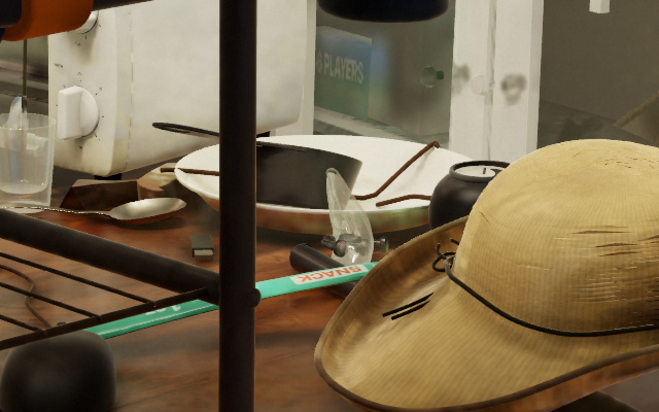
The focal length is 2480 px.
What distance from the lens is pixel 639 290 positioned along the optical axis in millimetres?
1297

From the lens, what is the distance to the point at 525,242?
1.311 meters

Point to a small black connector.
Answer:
[203,249]

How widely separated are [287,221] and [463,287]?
358 mm

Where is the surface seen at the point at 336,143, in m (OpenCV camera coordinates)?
(0.005, -0.046, 1.852)

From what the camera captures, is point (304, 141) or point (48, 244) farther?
point (304, 141)

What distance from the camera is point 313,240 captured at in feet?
5.528

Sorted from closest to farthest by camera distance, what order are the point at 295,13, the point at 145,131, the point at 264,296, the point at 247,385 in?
the point at 247,385, the point at 264,296, the point at 145,131, the point at 295,13

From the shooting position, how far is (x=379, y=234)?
170.3 cm

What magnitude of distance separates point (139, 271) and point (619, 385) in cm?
39.5

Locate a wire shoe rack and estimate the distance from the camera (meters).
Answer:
[237, 351], 1.072 meters

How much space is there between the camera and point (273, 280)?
147.0 cm

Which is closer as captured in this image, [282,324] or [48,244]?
[48,244]

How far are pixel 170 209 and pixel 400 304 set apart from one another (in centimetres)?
34.0

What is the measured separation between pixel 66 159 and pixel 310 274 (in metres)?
0.362

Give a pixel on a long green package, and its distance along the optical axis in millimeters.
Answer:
(279, 287), 1457 millimeters

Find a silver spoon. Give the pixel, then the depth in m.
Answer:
[139, 215], 1.726 m

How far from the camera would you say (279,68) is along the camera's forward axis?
1894mm

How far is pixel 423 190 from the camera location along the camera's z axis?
5.891ft

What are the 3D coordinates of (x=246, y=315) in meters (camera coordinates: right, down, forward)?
(-0.036, 0.047, 1.069)

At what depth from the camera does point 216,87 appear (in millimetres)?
1834
